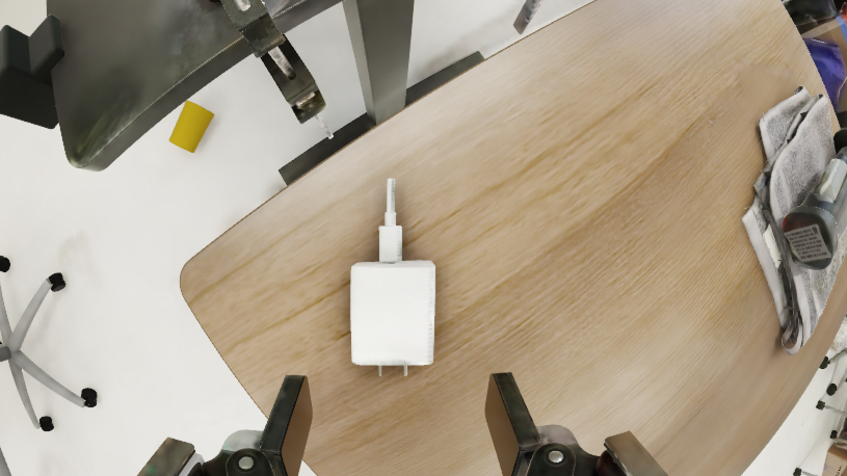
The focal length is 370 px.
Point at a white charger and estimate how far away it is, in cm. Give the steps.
Location: (402, 323)
Endpoints: (393, 178), (393, 364)
Apparent size = 364 - 178 = 186 px
Real size ~ 8.8 cm
Depth = focal length * real size / apparent size = 370 * 8.8 / 186 = 17.5 cm
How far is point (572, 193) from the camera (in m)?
0.191
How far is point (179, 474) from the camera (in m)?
0.065
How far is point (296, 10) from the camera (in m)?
0.195
